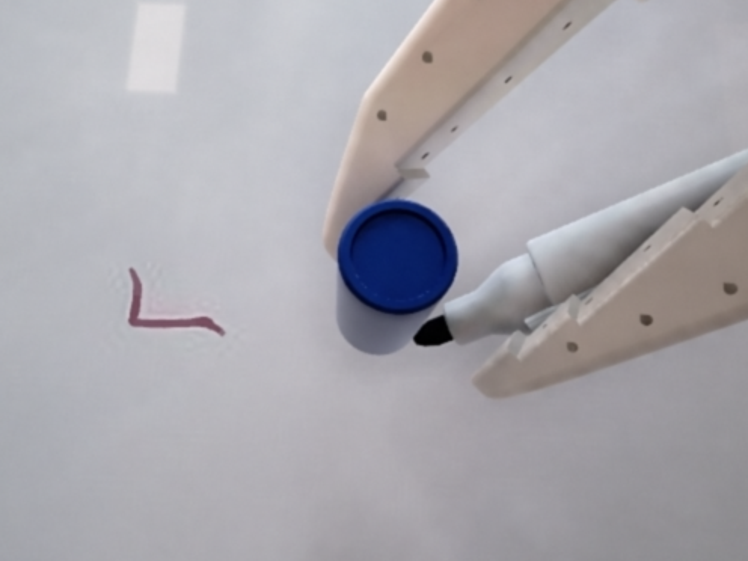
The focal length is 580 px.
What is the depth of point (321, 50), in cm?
15.7
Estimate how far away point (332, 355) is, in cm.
13.8
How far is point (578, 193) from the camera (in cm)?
14.9
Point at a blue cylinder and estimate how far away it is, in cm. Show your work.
Pixel: (382, 293)
Edge pixels: (336, 277), (453, 277)
Apparent span = 453 - 336 = 117 px
True span: about 1.6 cm
Distance = focal length * true span / apparent span = 580 * 1.6 / 117 = 7.9 cm
